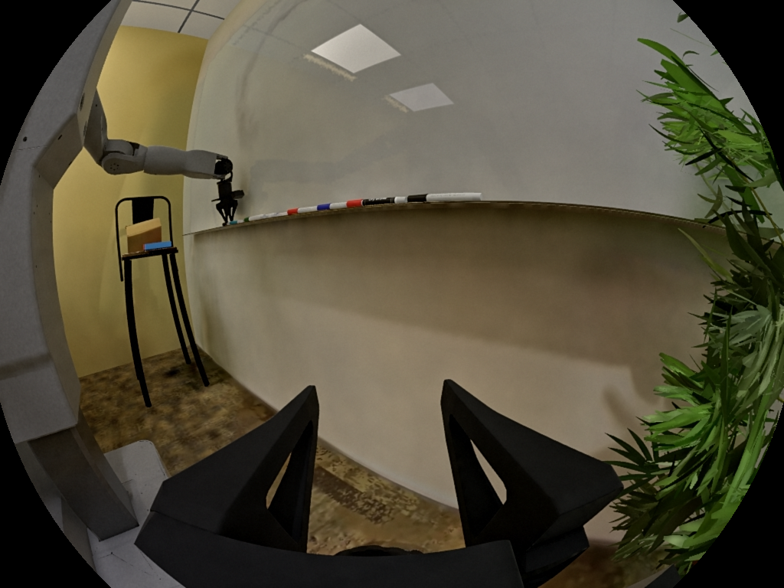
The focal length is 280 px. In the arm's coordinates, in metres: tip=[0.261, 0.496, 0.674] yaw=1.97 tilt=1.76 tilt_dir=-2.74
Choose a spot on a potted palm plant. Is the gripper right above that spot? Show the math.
Potted palm plant: at (686, 384)
Going straight down, the gripper lands: below the picture
Error right in the picture ≈ 0.345 m
Error up in the picture ≈ 0.035 m
Picture right, in the arm's axes = (cos(yaw), sin(yaw)) = (cos(1.97), sin(1.97)) = (-0.389, 0.921)
Picture up, in the arm's axes = (-sin(yaw), cos(yaw)) = (-0.921, -0.389)
Move = error right · picture right + error up · picture up = 0.345 · (-0.389, 0.921) + 0.035 · (-0.921, -0.389) = (-0.166, 0.304) m
Target = tip + move = (0.261, 0.496) + (-0.166, 0.304) = (0.095, 0.800) m
Length of the move = √((-0.166)² + 0.304²) = 0.346 m
Lined up (within 0.02 m)? 0.346 ≥ 0.02, so no
